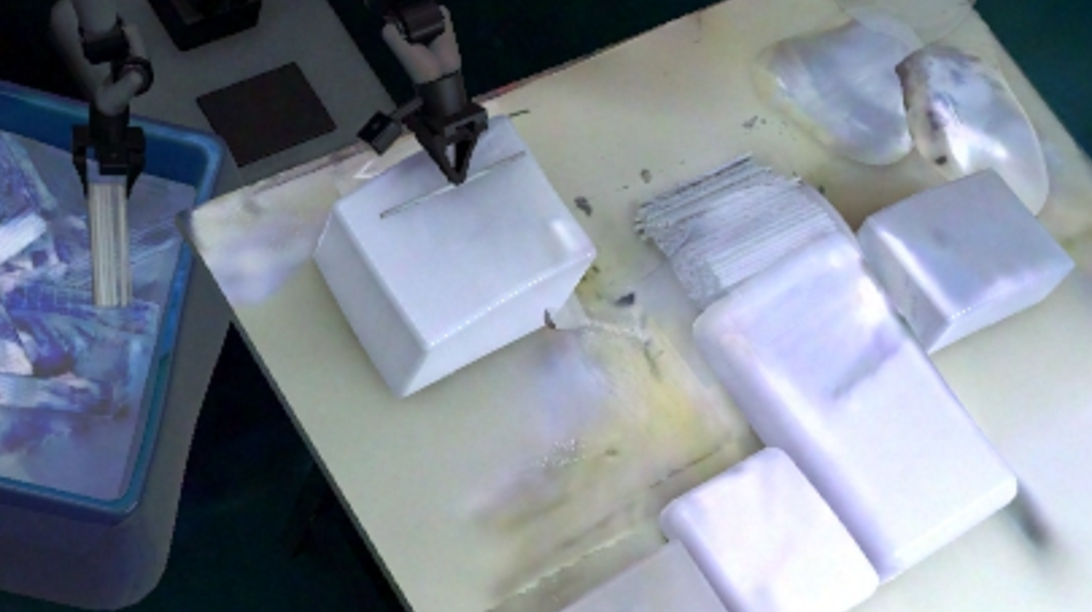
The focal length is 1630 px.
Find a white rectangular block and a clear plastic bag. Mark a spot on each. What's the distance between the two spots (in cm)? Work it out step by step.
White rectangular block: pixel (454, 303), depth ≈ 193.5 cm
Clear plastic bag: pixel (114, 279), depth ≈ 231.8 cm
Difference across the image ≈ 48.4 cm
Depth difference = 231.8 − 193.5 = 38.3 cm
Distance = √(difference across the image² + depth difference²) = √(48.4² + 38.3²) = 61.7 cm
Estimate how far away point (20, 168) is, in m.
2.464
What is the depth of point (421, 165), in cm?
201.3
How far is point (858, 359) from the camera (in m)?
2.127
